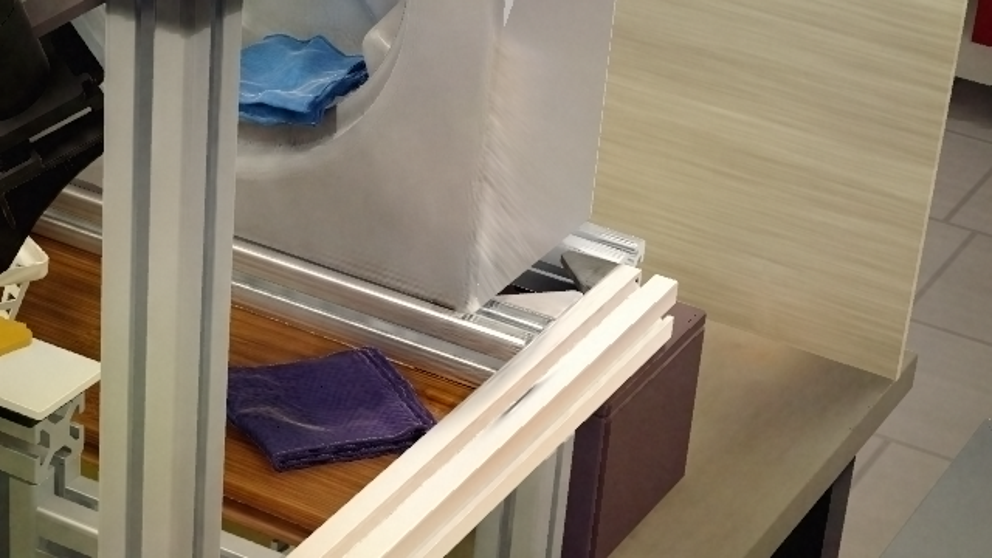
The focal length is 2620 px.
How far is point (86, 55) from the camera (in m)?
1.358
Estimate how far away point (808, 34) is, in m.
1.742
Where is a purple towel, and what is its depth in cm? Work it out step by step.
Pixel: (371, 422)
Endpoints: (230, 422), (416, 395)
Size in the image = √((416 - 230)² + (422 - 395)²) = 188 px
Real size ≈ 11.0 cm
Depth = focal length · real size / size in the image = 2620 · 11.0 / 188 = 153.3 cm
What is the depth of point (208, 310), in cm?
105.4
